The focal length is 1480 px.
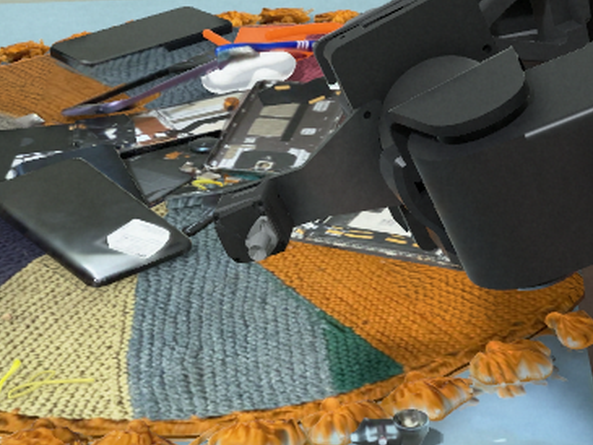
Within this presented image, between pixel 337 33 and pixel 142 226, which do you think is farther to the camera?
pixel 142 226

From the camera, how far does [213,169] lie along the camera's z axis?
942mm

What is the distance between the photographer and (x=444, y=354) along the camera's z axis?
73.1 cm

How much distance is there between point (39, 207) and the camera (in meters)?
0.892

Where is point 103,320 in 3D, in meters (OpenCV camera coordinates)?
(-0.102, 0.052, 0.779)

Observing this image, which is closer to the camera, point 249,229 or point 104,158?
point 249,229

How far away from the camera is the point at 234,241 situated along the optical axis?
61.7 centimetres

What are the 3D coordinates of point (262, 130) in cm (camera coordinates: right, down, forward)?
(-2.3, -6.2, 100.1)

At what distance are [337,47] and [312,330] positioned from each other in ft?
0.653

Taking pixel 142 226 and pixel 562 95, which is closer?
pixel 562 95

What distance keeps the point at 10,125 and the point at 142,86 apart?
0.112m

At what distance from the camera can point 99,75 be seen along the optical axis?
44.89 inches

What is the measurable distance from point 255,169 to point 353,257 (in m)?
0.139

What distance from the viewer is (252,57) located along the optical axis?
1.082 m

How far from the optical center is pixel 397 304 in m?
0.780

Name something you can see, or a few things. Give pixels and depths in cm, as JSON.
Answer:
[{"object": "black phone component", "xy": [291, 95], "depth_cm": 76.9}, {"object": "black glossy phone", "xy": [124, 236], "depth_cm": 85.0}]

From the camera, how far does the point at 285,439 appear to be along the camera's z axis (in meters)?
0.665

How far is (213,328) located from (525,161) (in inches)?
11.28
